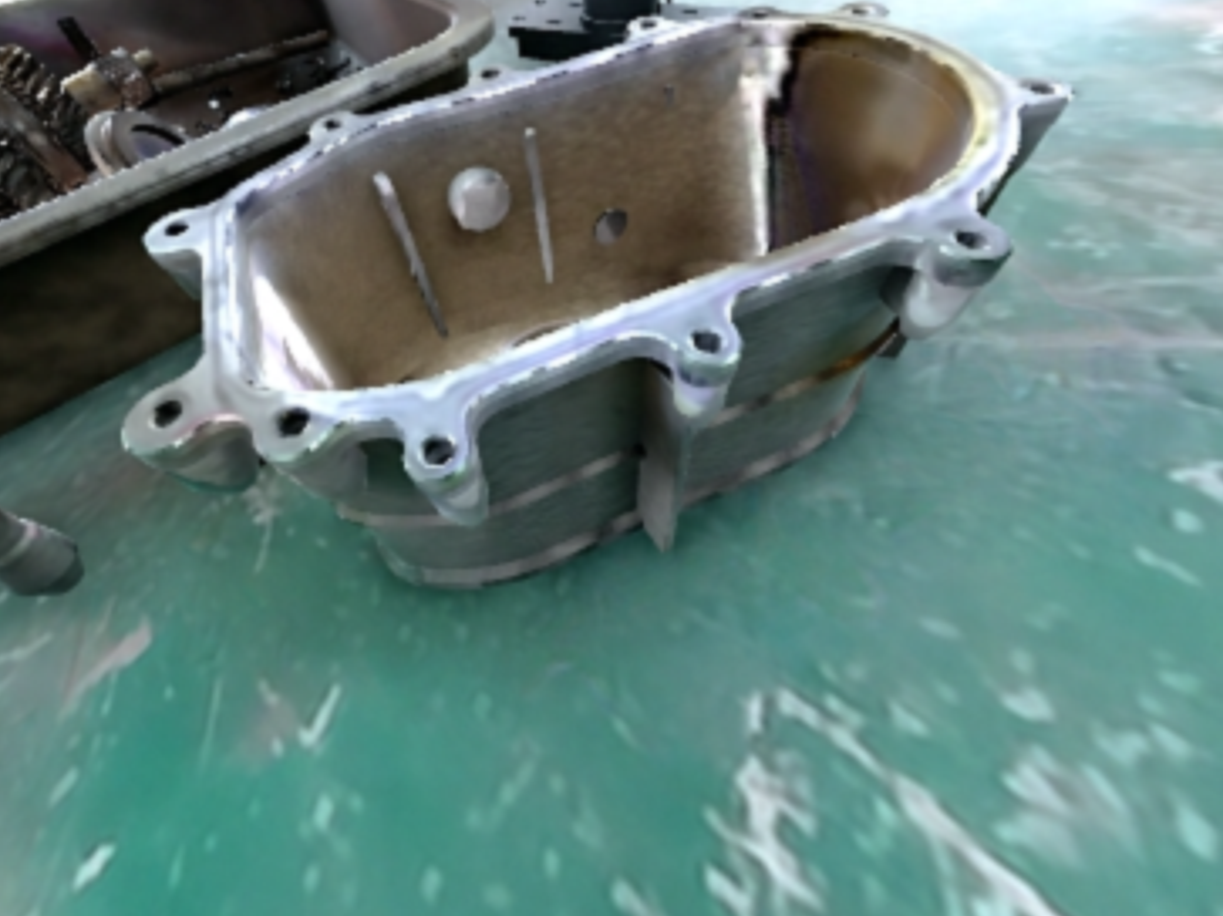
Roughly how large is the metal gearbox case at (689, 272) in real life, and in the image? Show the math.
Real size: about 23.2 cm
Edge pixels: (128, 449), (1017, 169)
Apparent size = sqrt((1017 - 128)^2 + (449 - 169)^2) = 932 px
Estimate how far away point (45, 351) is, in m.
0.286
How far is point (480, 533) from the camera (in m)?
0.189
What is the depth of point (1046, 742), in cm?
17.0
